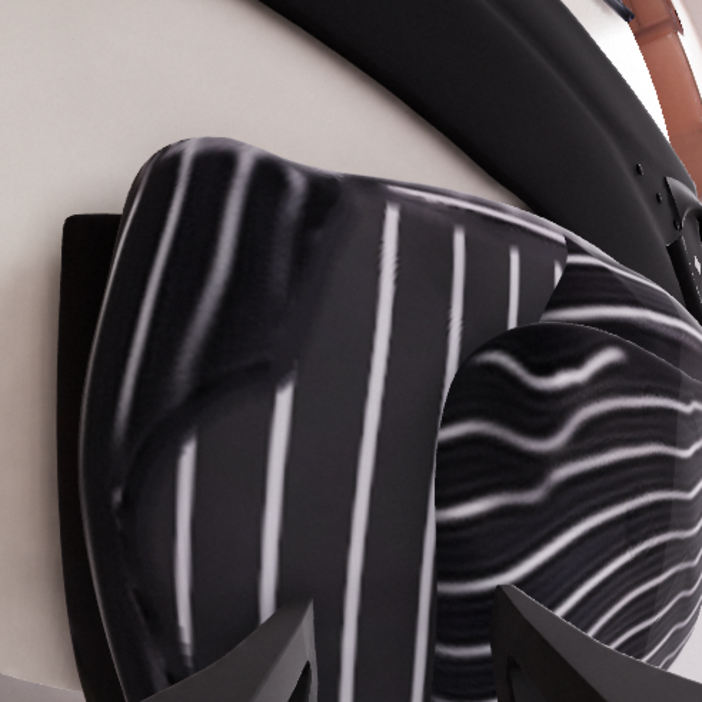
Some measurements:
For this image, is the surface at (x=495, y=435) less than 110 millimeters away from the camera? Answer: yes
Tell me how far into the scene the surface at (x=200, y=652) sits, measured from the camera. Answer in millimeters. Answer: I'd say 65 millimeters.
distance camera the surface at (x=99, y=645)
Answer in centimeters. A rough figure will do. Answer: I'd estimate 9 centimeters.
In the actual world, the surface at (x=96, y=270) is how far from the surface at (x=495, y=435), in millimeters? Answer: Just about 98 millimeters.
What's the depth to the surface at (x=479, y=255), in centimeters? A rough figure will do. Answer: The depth is 10 centimeters.
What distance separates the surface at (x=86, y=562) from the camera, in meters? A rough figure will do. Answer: Estimated at 0.09 meters.
